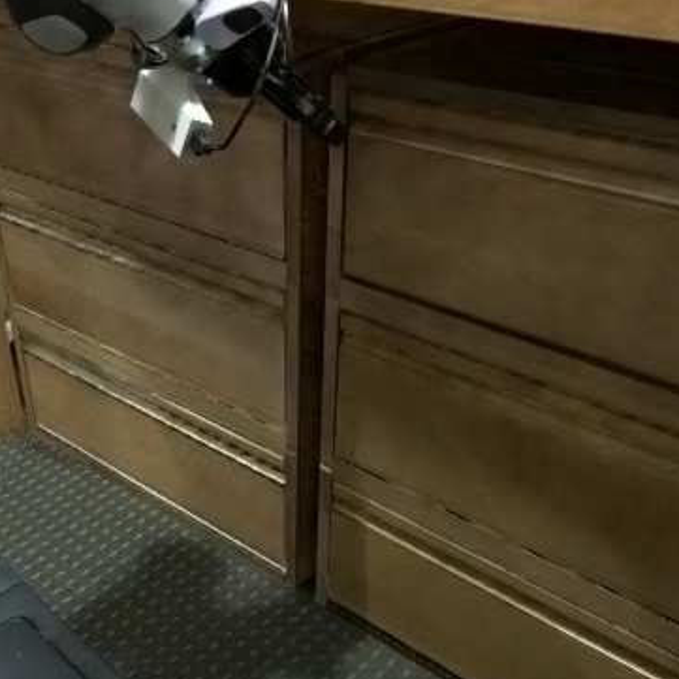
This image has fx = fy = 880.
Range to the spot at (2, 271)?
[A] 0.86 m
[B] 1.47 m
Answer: B
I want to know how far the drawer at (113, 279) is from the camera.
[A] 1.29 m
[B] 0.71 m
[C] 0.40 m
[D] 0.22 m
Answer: A
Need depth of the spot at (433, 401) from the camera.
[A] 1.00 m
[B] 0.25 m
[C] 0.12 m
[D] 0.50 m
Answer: A
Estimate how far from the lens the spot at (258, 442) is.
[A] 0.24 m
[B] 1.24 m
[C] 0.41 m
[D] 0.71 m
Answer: B
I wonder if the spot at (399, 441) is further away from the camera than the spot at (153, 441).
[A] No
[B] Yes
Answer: A
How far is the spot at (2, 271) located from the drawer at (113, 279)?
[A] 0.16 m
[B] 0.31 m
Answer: B
